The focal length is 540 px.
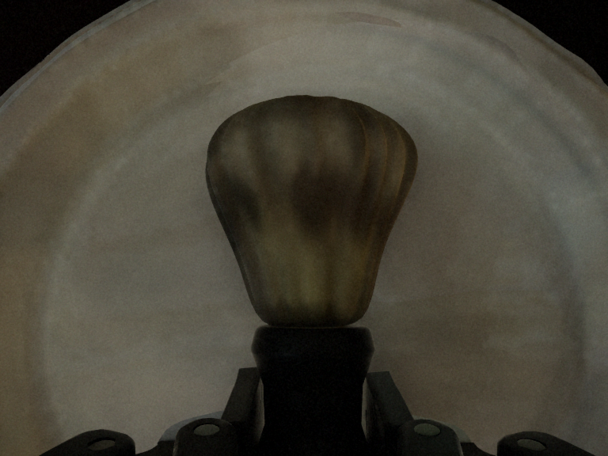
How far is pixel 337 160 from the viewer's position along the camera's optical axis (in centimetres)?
13.1

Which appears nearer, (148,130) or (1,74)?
(148,130)

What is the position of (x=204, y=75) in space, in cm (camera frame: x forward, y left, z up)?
(20.1, 3.7, 5.7)

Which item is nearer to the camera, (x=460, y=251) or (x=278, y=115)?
(x=278, y=115)

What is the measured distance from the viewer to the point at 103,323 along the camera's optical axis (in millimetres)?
188

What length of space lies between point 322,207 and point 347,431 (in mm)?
55

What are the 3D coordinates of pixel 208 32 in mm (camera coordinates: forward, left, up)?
(193, 34, 70)

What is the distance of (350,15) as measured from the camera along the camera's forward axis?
19.4 centimetres

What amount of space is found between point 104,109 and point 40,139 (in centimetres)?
2.4

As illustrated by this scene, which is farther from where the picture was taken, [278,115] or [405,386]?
[405,386]

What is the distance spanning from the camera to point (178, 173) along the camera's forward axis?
0.198m

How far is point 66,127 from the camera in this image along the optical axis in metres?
0.187

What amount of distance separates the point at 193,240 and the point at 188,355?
40mm

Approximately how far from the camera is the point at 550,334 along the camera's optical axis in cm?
18.5

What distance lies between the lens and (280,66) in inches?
8.00

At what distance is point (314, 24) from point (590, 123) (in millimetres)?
101

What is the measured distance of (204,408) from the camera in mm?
184
